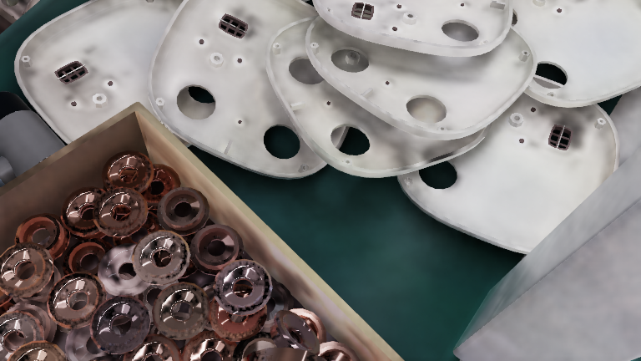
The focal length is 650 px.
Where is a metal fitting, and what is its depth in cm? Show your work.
Pixel: (234, 271)
Opposite edges: (213, 292), (272, 282)
Span in pixels = √((272 − 213)² + (292 − 282)²) = 60 px
Real span ≈ 2.1 cm
Depth = focal length × real span / span in pixels = 650 × 2.1 / 60 = 22.8 cm
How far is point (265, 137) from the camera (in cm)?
34.4
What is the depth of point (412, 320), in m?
0.307
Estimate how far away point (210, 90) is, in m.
0.333
